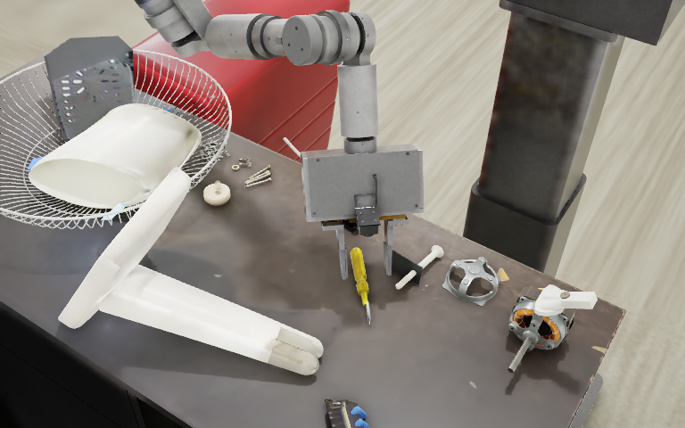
- Give me the depth of the yellow screwdriver at (359, 262). Report lengths in m. Digits only.
= 1.076
- Need the closer of the white wire fan guard at (112, 213) and the cream motor cover at (96, 168) to the camera.
= white wire fan guard
- Give the depth of the cream knob pin at (403, 264) relative to the camera. Report lengths in m. Digits only.
= 1.067
